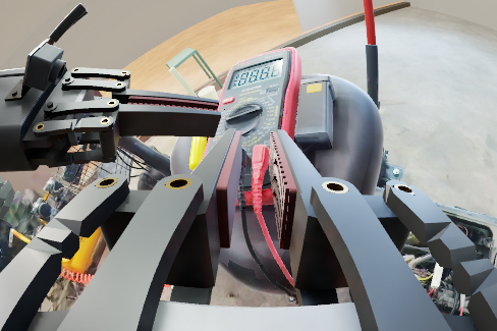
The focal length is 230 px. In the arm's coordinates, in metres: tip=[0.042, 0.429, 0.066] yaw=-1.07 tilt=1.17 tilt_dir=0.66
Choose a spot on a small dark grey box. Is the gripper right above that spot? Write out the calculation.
Small dark grey box: at (319, 126)
Where the gripper would land: (287, 220)
Gap right in the image ≈ 0.039 m
Gap up in the image ≈ 0.051 m
Image right, in the arm's axes = (cos(yaw), sin(yaw)) = (cos(-1.07), sin(-1.07)) = (0.480, -0.877)
Image up, in the arm's axes = (-sin(yaw), cos(yaw)) = (0.877, 0.480)
Move = gap right × image right + gap up × image up = 0.039 × (0.480, -0.877) + 0.051 × (0.877, 0.480) = (0.063, -0.010) m
Target = tip + move = (0.042, 0.429) + (0.063, -0.010) = (0.105, 0.419) m
Distance to move = √(0.063² + (-0.010)²) = 0.064 m
Lined up (within 0.02 m)? 0.064 ≥ 0.02, so no
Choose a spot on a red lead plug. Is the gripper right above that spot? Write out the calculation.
Red lead plug: at (258, 171)
Where the gripper would land: (287, 220)
Gap right in the image ≈ -0.009 m
Gap up in the image ≈ 0.016 m
Image right, in the arm's axes = (cos(yaw), sin(yaw)) = (cos(-1.07), sin(-1.07)) = (0.480, -0.877)
Image up, in the arm's axes = (-sin(yaw), cos(yaw)) = (0.877, 0.480)
Move = gap right × image right + gap up × image up = -0.009 × (0.480, -0.877) + 0.016 × (0.877, 0.480) = (0.010, 0.016) m
Target = tip + move = (0.042, 0.429) + (0.010, 0.016) = (0.052, 0.445) m
Distance to move = √(0.010² + 0.016²) = 0.019 m
Lined up (within 0.02 m)? 0.019 < 0.02, so yes
